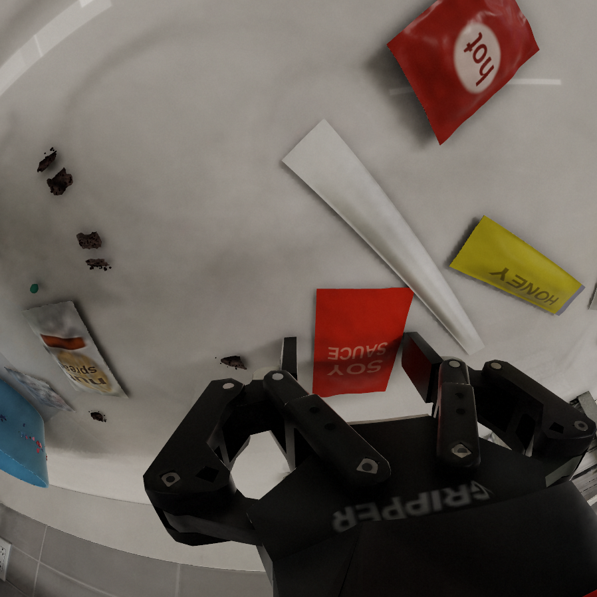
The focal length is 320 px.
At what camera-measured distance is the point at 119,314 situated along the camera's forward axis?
0.15 m

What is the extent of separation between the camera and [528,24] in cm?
6.1

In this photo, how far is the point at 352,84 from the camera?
8.8 centimetres

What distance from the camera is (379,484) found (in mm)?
63

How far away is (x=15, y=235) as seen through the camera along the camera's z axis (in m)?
0.12

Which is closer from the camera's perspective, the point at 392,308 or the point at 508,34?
the point at 508,34

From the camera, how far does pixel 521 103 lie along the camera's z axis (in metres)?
0.09

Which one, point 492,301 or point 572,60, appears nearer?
point 572,60

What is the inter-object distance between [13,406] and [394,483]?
32.2 cm

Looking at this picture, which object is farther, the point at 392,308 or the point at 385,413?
the point at 385,413

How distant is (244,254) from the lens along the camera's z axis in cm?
13.0

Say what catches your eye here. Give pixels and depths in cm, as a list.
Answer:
- yellow packet (480, 260): 12.7 cm
- blue bowl (11, 449): 17.1 cm
- small red packet (461, 59): 6.8 cm
- nut spread packet (48, 320): 15.0 cm
- grey printed packet (38, 389): 20.6 cm

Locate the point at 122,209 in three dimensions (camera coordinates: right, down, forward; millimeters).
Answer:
(-73, -36, 114)

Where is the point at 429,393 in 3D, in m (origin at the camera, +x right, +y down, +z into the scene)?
(0.059, 0.044, 0.132)

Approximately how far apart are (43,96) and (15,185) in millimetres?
47

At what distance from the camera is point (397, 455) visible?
0.08 m

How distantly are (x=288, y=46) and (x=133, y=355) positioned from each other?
176mm

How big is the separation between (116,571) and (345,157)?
0.70 m
